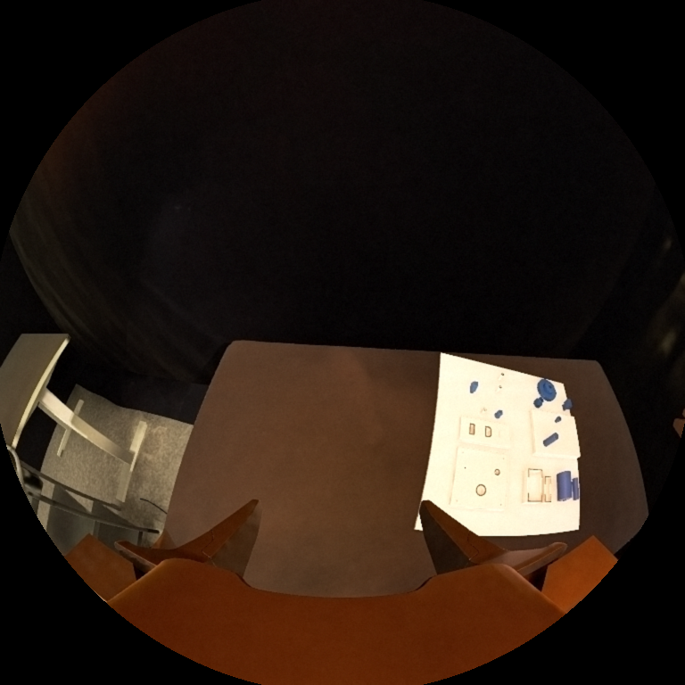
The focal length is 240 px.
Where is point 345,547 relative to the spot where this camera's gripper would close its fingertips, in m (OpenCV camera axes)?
(0.006, 0.222, 0.170)

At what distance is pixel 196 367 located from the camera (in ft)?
4.29

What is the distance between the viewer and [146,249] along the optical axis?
722mm

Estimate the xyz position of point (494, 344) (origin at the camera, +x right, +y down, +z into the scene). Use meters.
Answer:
(0.733, 0.011, 1.011)

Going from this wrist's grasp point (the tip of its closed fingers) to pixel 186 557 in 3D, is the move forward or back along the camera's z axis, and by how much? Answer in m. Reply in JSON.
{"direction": "back", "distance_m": 0.056}

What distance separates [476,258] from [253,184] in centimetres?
76.4

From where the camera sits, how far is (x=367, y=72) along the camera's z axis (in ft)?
1.09

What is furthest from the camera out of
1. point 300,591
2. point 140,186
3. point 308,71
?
point 140,186

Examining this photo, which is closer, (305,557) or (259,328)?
(305,557)

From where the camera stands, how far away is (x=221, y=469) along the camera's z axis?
0.35 metres

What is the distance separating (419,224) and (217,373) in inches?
27.49

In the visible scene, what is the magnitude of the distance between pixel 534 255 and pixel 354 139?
2.407ft

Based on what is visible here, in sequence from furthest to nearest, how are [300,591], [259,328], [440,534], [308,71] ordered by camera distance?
[259,328] → [308,71] → [300,591] → [440,534]

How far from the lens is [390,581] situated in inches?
9.13

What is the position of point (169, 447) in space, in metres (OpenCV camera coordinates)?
(-1.073, 0.648, 1.133)

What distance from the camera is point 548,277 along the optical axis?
71.5 centimetres

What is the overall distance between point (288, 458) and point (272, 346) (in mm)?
272

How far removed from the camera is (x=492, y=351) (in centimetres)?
104.9

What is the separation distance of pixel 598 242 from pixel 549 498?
1001 millimetres

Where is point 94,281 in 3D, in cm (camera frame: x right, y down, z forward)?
(-139.4, -34.4, 82.1)

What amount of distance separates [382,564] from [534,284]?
3.420ft

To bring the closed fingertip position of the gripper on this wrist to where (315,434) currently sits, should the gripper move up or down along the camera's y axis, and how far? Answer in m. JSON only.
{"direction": "down", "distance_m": 0.076}

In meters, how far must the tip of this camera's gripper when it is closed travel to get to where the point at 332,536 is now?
0.28

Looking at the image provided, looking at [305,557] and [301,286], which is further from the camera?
[301,286]

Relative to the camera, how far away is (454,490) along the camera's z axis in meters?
0.32

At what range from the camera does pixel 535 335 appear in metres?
0.95
